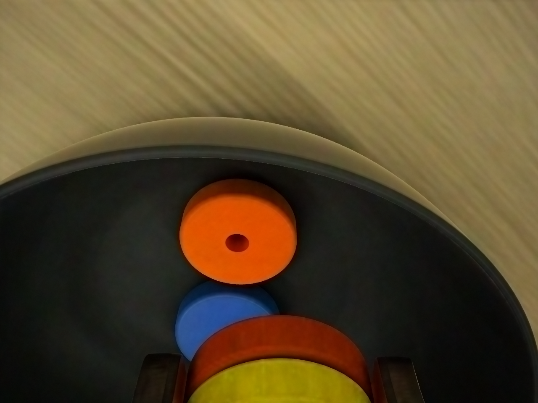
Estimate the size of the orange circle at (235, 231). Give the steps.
True span ≈ 3.6 cm
Opposite edges: (179, 231), (296, 231)
Span in the image = 296 − 179 = 117 px
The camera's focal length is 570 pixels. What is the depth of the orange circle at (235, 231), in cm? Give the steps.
Distance from the camera = focal length × true span / span in the image = 570 × 3.6 / 117 = 17.5 cm
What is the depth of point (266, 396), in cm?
9.2
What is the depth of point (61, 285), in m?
0.196
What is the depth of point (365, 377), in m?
0.106
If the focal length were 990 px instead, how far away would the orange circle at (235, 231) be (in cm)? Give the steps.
Distance from the camera = focal length × true span / span in the image = 990 × 3.6 / 117 = 30.5 cm
